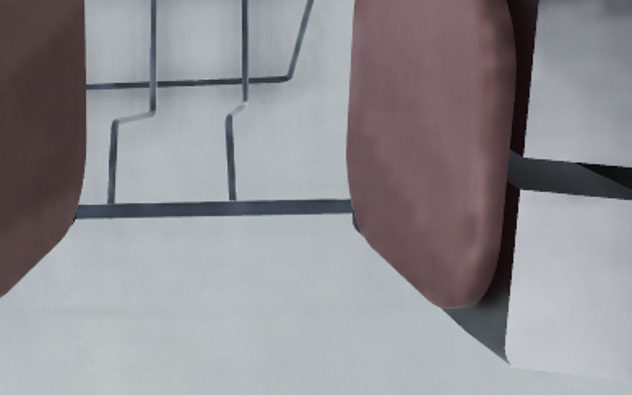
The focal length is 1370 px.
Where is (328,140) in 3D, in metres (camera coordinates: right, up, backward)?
(0.004, 0.017, -0.407)

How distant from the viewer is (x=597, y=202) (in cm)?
10.8

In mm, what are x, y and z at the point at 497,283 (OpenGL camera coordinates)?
(15, -7, -113)

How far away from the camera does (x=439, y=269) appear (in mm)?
118

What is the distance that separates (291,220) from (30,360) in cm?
8.7

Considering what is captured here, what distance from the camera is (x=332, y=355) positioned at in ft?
1.289

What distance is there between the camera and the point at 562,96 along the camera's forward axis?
0.347 ft

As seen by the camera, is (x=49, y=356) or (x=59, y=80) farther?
(x=49, y=356)

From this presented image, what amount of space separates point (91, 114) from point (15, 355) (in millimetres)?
76

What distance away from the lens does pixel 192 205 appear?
12.58 inches

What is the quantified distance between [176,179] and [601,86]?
309 millimetres

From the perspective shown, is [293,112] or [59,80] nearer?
[59,80]

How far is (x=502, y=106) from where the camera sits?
10.8cm

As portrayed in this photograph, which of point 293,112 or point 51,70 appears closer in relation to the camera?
point 51,70

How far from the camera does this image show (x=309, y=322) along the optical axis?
39.5 centimetres

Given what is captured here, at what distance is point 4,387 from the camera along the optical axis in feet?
1.300

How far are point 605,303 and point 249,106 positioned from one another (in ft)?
1.006
